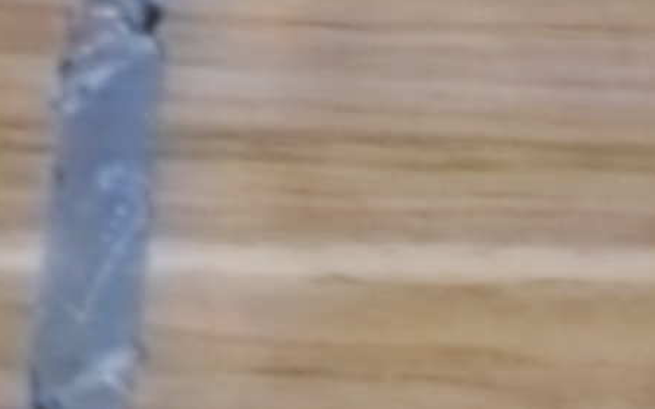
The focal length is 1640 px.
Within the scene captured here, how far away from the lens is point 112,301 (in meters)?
0.308

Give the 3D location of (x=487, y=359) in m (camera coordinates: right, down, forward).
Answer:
(0.029, 0.028, 0.298)

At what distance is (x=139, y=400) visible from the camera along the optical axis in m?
0.300

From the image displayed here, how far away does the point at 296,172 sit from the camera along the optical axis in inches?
12.45

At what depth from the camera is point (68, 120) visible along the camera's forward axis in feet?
1.065

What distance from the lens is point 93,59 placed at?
330 millimetres

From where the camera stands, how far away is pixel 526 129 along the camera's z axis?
0.316 m

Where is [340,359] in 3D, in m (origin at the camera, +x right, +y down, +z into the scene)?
(0.002, 0.028, 0.300)

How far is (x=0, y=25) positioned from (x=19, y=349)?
69mm

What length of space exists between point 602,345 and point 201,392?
0.241 feet

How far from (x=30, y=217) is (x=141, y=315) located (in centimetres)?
3.0

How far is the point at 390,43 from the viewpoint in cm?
32.6

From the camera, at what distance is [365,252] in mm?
308

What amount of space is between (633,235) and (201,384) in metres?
0.085

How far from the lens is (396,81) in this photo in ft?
1.059

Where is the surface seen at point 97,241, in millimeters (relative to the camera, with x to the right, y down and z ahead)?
(-43, 7, 314)
